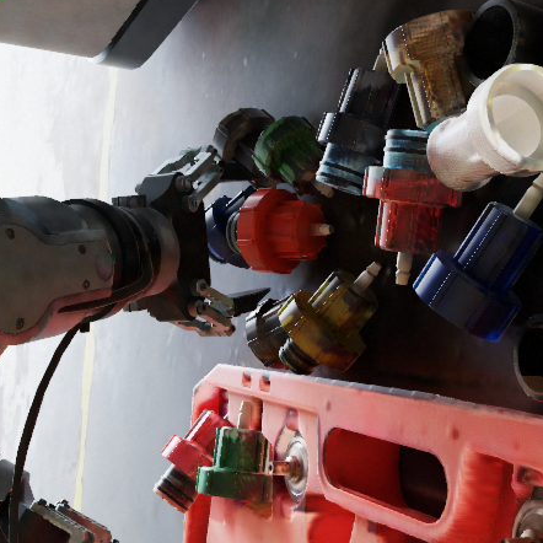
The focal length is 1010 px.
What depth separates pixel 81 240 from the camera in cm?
47.3

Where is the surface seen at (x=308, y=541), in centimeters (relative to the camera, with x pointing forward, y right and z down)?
(62.2, 2.3, 16.4)

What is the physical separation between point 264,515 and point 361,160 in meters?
0.25

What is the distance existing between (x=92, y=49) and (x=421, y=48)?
1.764ft

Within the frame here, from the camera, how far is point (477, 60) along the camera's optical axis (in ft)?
1.74

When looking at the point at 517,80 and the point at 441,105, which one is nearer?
the point at 517,80

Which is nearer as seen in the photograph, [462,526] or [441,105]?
[462,526]

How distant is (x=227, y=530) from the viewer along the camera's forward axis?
0.73 metres

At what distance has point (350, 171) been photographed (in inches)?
24.74

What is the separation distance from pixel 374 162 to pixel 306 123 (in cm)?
8.7

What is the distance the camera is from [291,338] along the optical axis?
0.63m

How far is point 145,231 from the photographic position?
22.30 inches

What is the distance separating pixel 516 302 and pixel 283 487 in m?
0.23

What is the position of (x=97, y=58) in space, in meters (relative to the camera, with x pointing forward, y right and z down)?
(1.030, -0.180, -0.220)

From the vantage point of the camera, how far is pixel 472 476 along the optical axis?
1.545 feet

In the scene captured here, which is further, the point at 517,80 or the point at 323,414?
the point at 323,414

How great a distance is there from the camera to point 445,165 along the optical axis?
20.82 inches
